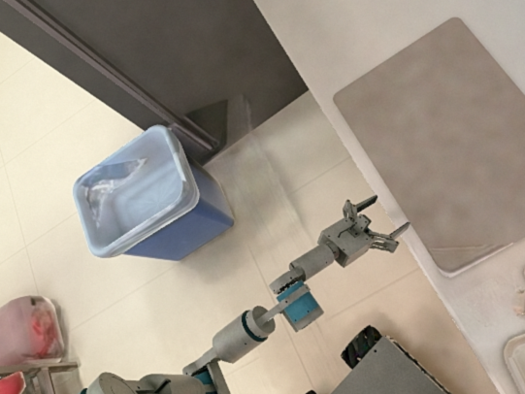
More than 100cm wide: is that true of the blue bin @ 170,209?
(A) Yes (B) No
B
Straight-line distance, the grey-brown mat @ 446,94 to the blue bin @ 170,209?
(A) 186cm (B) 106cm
B
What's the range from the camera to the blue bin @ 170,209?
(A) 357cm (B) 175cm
B
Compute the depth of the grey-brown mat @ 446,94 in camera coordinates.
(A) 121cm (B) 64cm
A
